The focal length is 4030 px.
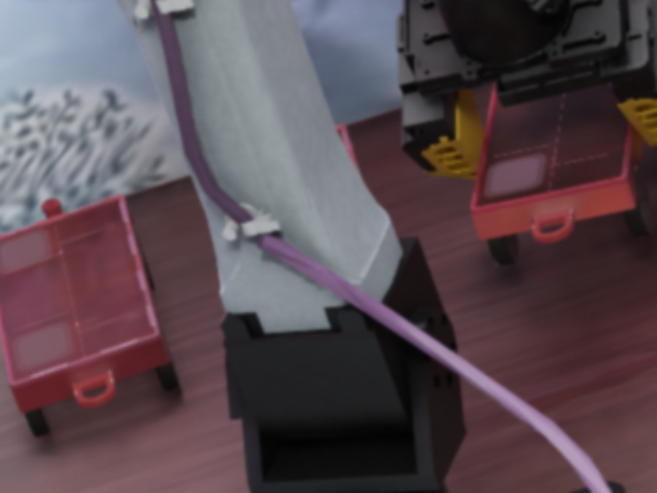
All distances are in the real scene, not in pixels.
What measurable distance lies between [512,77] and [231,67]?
0.316m

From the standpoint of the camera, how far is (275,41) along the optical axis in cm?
152.8

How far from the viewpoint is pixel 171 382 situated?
189.1 cm

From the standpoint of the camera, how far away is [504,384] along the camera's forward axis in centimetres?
182.5

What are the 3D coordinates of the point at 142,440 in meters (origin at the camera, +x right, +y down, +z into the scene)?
(-0.087, 0.091, 1.875)

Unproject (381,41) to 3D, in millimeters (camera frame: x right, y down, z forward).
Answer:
(27, -104, 2046)

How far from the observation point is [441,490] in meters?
1.620

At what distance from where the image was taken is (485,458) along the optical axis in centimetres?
177.8

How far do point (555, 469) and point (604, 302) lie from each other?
131 millimetres

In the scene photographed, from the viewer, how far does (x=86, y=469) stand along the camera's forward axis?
6.128ft

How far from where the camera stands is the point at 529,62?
1803 millimetres

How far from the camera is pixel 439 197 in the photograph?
1.990 metres

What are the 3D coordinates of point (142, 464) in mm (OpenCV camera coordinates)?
(-86, 101, 1857)

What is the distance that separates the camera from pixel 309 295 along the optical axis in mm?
1570
